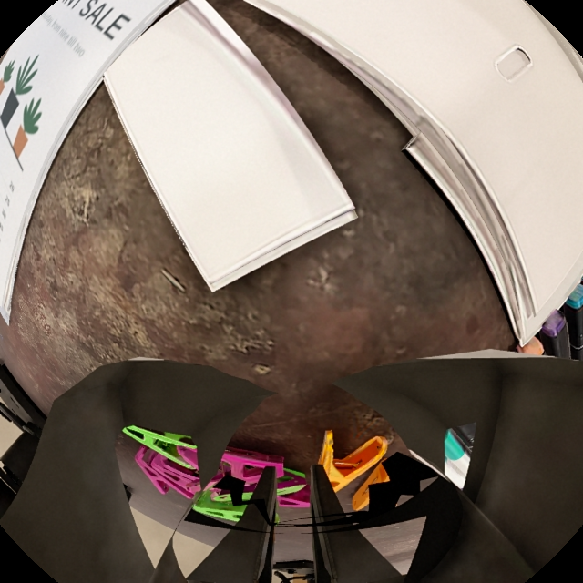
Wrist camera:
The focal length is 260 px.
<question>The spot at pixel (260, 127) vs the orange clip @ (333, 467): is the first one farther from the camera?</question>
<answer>no</answer>
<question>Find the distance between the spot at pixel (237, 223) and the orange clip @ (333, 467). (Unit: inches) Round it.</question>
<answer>5</answer>
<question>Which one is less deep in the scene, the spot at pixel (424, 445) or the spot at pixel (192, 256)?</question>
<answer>spot at pixel (424, 445)</answer>
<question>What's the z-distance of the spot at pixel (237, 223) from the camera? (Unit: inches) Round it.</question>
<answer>3</answer>
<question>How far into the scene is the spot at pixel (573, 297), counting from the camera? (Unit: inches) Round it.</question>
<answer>3</answer>
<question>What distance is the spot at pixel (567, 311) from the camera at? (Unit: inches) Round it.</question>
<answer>3</answer>
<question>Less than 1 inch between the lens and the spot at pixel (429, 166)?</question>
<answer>no</answer>
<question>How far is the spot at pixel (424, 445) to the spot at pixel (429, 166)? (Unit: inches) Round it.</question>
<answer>3</answer>
